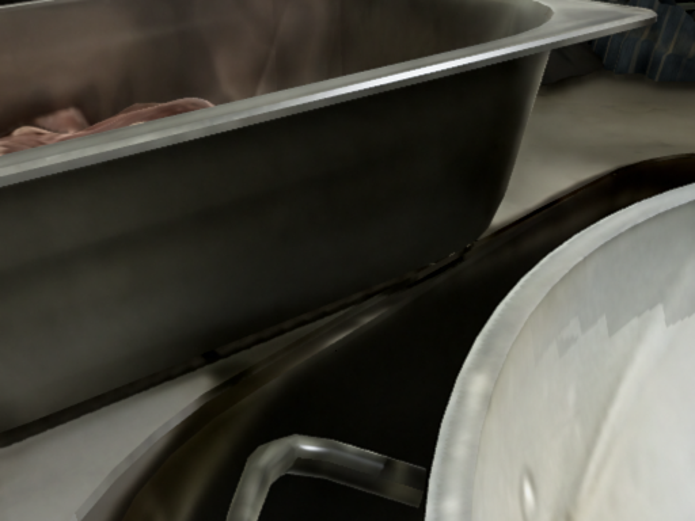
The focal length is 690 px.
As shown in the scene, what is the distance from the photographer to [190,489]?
0.697ft

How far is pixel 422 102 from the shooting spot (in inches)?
8.57

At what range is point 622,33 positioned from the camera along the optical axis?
1.581 ft

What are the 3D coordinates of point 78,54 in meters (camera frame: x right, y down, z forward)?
(-0.150, -0.114, 0.381)

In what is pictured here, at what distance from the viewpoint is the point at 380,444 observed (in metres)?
0.280

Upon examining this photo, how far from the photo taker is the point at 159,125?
170 millimetres

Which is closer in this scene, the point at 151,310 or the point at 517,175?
the point at 151,310

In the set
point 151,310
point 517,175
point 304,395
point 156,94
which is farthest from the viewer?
point 156,94

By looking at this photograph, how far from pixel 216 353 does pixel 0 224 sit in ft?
0.307

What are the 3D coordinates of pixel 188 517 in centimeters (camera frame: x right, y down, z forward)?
(-4.9, 7.9, 21.2)

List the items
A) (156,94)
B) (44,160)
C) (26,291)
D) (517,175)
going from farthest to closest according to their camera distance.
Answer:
(156,94) → (517,175) → (26,291) → (44,160)

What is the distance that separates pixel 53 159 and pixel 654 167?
308 millimetres

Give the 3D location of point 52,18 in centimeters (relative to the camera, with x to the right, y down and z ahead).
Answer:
(-15.9, -13.1, 37.0)

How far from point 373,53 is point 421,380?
192 millimetres

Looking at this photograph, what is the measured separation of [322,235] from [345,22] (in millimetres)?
218

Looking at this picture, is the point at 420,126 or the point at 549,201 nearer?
the point at 420,126

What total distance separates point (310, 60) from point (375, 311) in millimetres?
220

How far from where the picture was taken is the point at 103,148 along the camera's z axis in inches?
6.28

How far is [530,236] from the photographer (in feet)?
1.038

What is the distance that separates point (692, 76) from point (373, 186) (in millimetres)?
331

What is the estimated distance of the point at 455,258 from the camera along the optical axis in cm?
29.1

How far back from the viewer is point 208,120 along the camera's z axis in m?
0.171

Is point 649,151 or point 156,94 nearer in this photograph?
point 649,151
